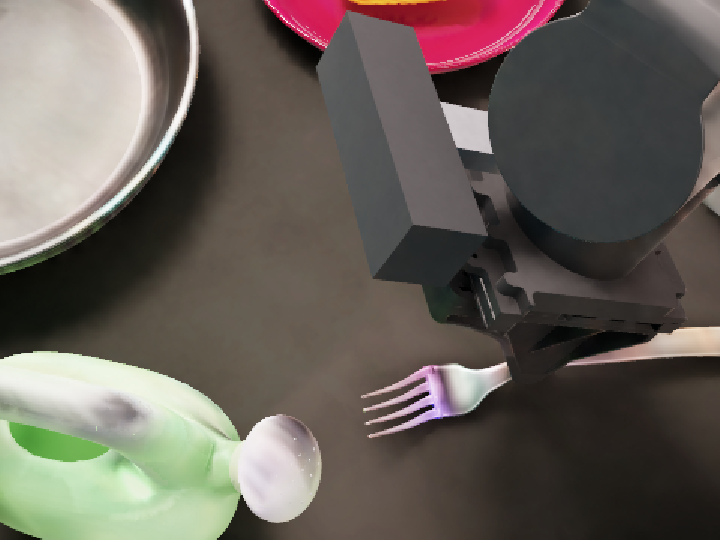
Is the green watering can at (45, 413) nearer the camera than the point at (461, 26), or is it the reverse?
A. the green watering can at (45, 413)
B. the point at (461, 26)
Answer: A. the green watering can at (45, 413)
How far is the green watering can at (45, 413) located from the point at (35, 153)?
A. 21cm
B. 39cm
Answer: A. 21cm
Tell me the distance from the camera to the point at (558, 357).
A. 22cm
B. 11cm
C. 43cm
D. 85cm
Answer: C. 43cm
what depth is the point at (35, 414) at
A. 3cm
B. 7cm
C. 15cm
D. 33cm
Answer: D. 33cm
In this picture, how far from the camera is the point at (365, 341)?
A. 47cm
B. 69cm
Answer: A. 47cm
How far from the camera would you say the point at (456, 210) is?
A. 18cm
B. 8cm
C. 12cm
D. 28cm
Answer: D. 28cm
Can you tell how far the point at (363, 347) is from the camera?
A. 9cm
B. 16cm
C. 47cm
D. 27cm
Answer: C. 47cm
